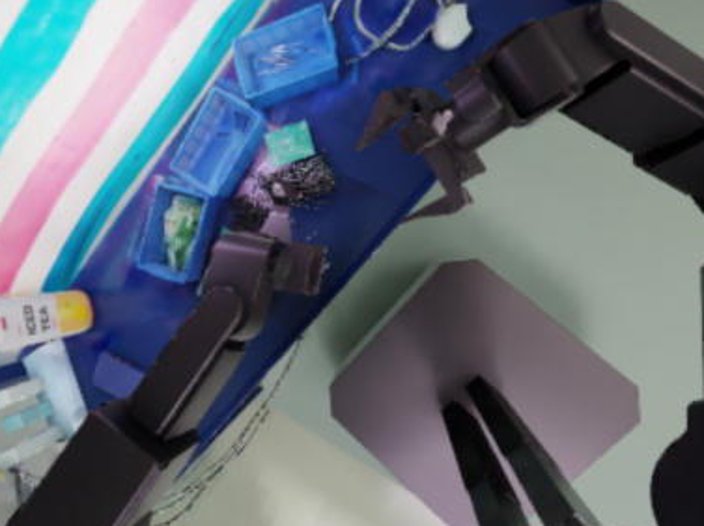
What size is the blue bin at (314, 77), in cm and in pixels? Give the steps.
Real size: about 14.8 cm
Opposite edges: (237, 78), (334, 39)
Size in the image = sqrt((334 - 237)^2 + (78 - 39)^2) = 105 px
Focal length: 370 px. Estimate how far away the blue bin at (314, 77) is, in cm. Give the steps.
Distance from the camera = focal length * real size / size in the image = 370 * 14.8 / 105 = 52.2 cm
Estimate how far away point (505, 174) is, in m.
1.182
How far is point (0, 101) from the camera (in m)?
0.493
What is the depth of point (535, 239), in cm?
117.0
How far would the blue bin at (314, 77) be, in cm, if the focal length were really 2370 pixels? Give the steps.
Distance from the camera = focal length * real size / size in the image = 2370 * 14.8 / 105 = 334.1 cm
